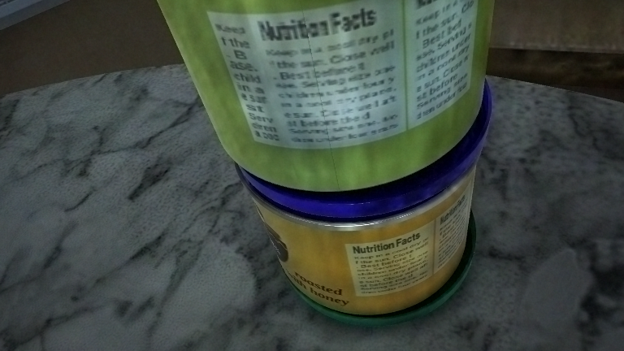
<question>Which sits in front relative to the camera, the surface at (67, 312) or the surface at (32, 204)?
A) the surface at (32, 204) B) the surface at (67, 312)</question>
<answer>B)</answer>
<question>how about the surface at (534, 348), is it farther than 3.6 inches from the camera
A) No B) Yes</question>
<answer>B)</answer>
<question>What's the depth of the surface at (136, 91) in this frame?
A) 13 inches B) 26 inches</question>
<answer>A)</answer>
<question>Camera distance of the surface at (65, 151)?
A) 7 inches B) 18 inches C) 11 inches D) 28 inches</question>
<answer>C)</answer>
